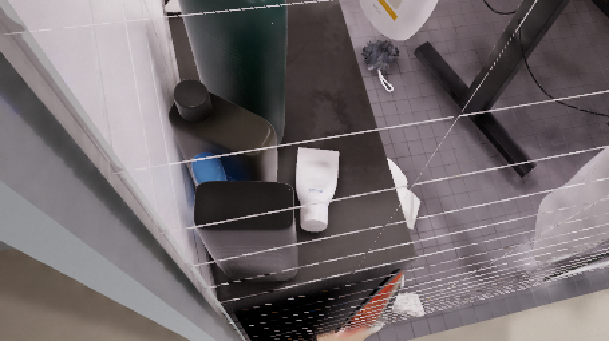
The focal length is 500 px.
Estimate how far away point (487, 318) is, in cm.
150.8
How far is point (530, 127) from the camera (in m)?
1.725
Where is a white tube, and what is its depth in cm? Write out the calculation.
Pixel: (321, 175)
Opposite edges: (295, 176), (337, 179)
Size in the image = √((337 - 295)² + (179 - 176)²) = 42 px
Actual size ≈ 4.3 cm
Distance = focal length · actual size / size in the image = 500 · 4.3 / 42 = 51.2 cm
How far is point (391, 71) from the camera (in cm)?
169.2
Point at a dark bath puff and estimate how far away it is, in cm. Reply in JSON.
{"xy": [379, 55], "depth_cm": 161.3}
